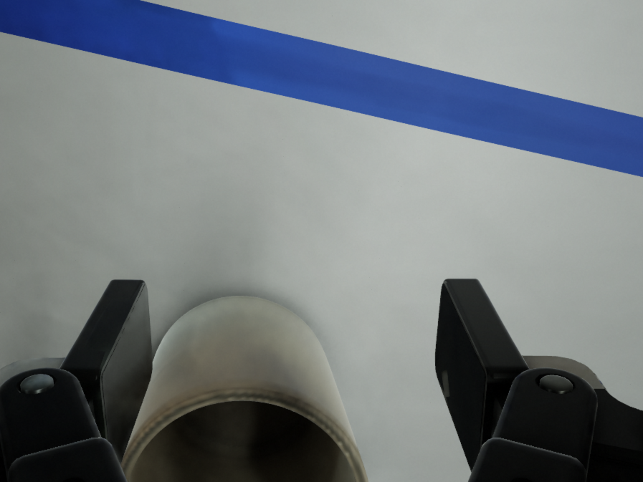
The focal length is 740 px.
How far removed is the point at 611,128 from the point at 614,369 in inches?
4.26

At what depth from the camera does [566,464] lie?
0.278 ft

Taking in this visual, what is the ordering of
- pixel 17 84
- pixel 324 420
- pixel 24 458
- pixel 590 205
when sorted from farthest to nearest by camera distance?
1. pixel 590 205
2. pixel 17 84
3. pixel 324 420
4. pixel 24 458

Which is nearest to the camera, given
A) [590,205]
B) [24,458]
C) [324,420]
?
[24,458]

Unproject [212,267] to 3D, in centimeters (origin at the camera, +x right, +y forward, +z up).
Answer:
(-4.6, 31.3, -1.1)

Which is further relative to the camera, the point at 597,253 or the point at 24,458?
the point at 597,253

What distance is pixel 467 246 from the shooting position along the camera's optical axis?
32.0 cm

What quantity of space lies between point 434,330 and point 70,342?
0.157m

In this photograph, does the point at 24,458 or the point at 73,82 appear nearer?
the point at 24,458

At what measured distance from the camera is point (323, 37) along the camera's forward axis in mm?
295

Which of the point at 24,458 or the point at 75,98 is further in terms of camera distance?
the point at 75,98

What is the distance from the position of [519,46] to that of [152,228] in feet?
0.546

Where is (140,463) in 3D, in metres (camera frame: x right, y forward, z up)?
(-0.064, 0.258, -0.078)

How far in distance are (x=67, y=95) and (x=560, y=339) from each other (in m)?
0.234

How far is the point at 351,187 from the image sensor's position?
1.016 ft

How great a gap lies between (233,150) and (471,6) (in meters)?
0.110

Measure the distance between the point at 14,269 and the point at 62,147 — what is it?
56mm

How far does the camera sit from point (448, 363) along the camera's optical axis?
0.144 metres

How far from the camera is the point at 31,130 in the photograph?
0.294 meters

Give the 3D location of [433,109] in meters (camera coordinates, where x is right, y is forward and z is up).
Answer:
(0.045, 0.305, 0.054)

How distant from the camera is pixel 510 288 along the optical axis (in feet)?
1.069

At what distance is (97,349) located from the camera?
0.120 m

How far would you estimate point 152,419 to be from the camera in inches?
8.69
